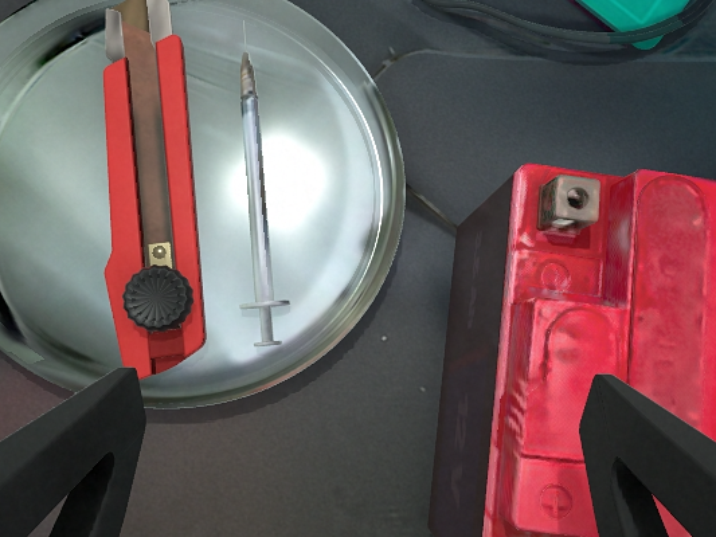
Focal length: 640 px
range to the spot at pixel (124, 275) (cm): 21.4
the syringe seen at (258, 253) distance to camera (cm): 22.1
lens-to-spot at pixel (700, 149) distance (cm): 25.2
depth at the red utility knife seen at (141, 188) (cm): 22.3
sensor-to-spot at pixel (156, 152) distance (cm): 22.5
